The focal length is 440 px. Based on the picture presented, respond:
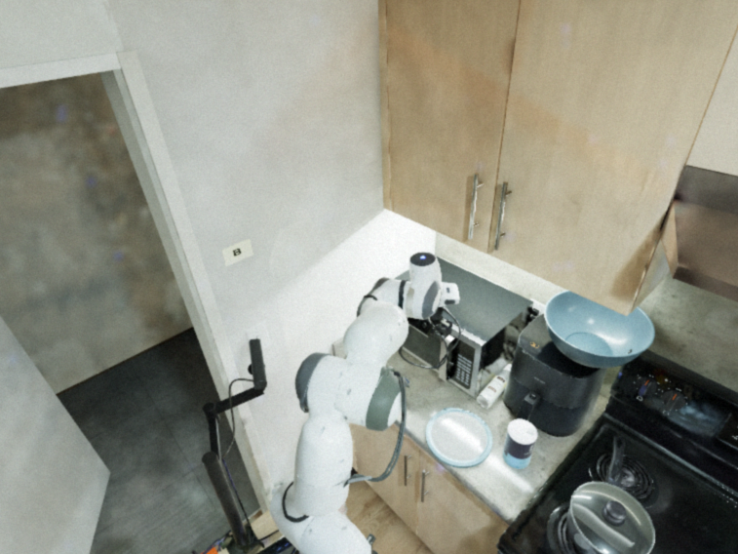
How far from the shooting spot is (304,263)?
1.461m

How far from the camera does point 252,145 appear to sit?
3.805 feet

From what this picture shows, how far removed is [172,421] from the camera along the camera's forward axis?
8.600 feet

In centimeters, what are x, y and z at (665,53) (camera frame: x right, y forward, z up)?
(53.6, 79.4, 40.4)

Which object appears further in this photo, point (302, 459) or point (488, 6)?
point (488, 6)

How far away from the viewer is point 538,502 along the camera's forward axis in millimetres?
1226

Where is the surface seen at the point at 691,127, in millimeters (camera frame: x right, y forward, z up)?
(595, 810, 276)

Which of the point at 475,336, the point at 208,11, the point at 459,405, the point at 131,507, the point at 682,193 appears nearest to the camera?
the point at 682,193

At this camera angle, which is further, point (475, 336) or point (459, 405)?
point (459, 405)

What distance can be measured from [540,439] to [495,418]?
15.4 centimetres

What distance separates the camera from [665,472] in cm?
129.3

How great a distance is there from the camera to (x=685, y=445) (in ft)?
4.195

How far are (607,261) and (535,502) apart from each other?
69.9cm

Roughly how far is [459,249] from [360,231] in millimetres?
480

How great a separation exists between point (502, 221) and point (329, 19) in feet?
2.346

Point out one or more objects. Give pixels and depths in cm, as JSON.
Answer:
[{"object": "clear glass lid", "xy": [602, 530], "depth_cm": 106.4}]

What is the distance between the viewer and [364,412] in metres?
0.798

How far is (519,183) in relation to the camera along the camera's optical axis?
1134 millimetres
